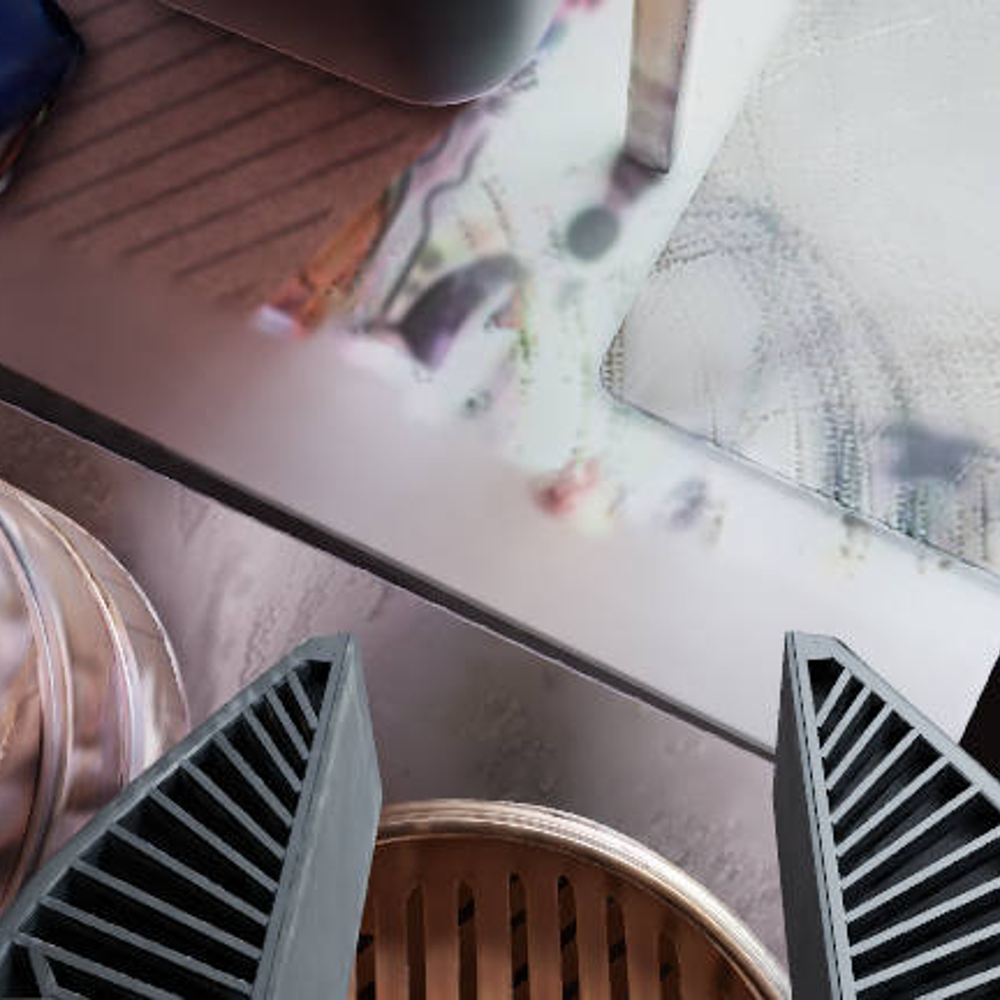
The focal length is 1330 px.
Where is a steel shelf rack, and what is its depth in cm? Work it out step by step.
Pixel: (674, 54)
Edges: (627, 83), (694, 87)
Apparent size = sqrt((694 - 627)^2 + (87 - 83)^2) = 67 px
Actual size ≈ 3.1 cm
Depth = focal length * actual size / apparent size = 1330 * 3.1 / 67 = 61.5 cm
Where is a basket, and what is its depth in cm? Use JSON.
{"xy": [700, 924], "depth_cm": 33.0}
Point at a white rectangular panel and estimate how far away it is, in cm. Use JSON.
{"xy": [880, 255], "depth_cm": 65.5}
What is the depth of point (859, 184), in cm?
66.3
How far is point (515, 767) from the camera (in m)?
0.466
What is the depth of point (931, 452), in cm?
63.3
